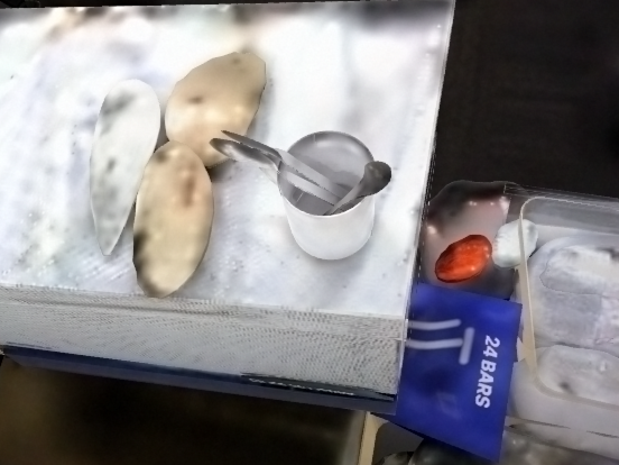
(1) What's the depth to the surface at (x=366, y=135), in millimeters?
Solution: About 646 mm from the camera.
(2) What's the depth to the grey utensil located at (x=297, y=167), in millimeters?
Solution: About 548 mm from the camera.
(3) What's the depth to the grey spoon located at (x=370, y=179), in millimeters?
Solution: About 518 mm from the camera.
(4) What's the depth to the surface at (x=283, y=44), in millimeters?
Solution: About 700 mm from the camera.
